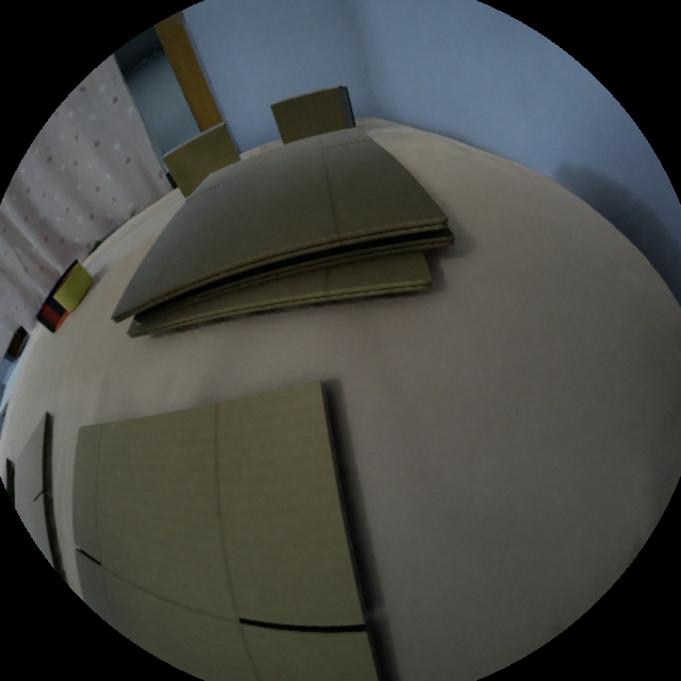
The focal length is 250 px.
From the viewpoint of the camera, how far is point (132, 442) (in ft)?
0.33

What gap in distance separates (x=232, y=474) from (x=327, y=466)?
0.04 metres

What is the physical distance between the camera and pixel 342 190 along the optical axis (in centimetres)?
12.9

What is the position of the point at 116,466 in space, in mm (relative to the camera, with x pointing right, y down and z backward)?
(-132, 74, -94)

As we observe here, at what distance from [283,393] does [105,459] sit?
0.14 m

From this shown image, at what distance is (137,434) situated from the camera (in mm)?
103

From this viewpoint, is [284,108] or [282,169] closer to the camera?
[282,169]

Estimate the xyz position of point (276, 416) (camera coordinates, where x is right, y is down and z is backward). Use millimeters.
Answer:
(-26, 30, -96)

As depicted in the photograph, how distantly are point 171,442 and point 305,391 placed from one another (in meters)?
0.07

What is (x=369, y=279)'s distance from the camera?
0.12m

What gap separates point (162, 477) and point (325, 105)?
524mm

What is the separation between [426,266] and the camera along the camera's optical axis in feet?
0.37

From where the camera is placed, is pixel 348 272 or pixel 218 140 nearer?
pixel 348 272

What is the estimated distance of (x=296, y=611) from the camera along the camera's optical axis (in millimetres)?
51

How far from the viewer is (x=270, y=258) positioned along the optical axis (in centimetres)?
11.1

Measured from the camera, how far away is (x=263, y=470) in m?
0.08

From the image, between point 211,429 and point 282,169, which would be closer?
point 211,429
